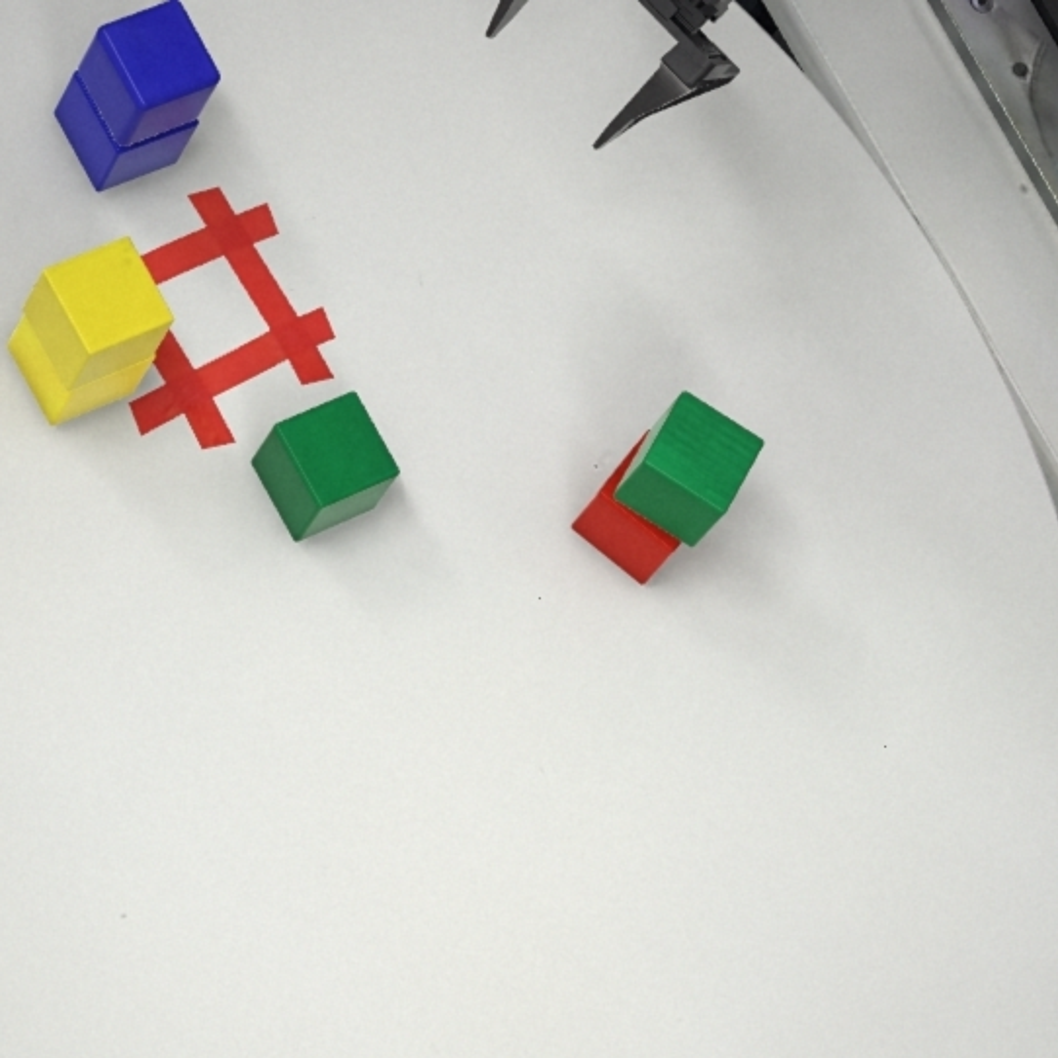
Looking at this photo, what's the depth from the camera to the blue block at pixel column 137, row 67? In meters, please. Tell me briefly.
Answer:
2.44 meters, roughly.
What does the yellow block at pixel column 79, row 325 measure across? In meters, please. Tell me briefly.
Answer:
About 0.07 meters.
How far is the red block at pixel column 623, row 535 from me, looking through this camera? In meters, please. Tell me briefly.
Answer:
Its depth is about 2.51 meters.
